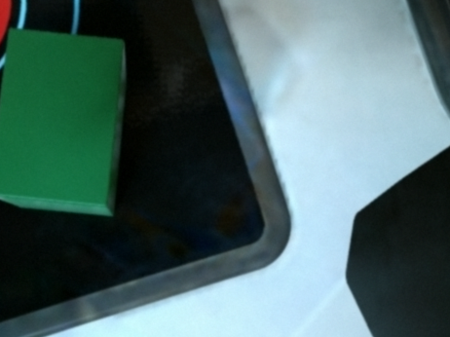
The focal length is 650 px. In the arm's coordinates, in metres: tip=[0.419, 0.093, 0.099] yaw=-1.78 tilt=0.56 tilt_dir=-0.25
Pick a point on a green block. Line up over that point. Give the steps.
Green block: pixel (55, 160)
Going straight down, the gripper lands at: (152, 249)
Gap right in the picture ≈ -0.022 m
Gap up in the picture ≈ 0.019 m
Picture right, in the arm's axes = (cos(yaw), sin(yaw)) = (cos(-1.78), sin(-1.78)) = (-0.208, -0.978)
Picture up, in the arm's axes = (-sin(yaw), cos(yaw)) = (0.978, -0.208)
Move = gap right × picture right + gap up × picture up = -0.022 × (-0.208, -0.978) + 0.019 × (0.978, -0.208) = (0.023, 0.018) m
Goal = tip + move = (0.419, 0.093) + (0.023, 0.018) = (0.442, 0.111) m
Distance to move = √(0.023² + 0.018²) = 0.029 m
Lined up to begin with (within 0.02 m)? 0.029 ≥ 0.02, so no
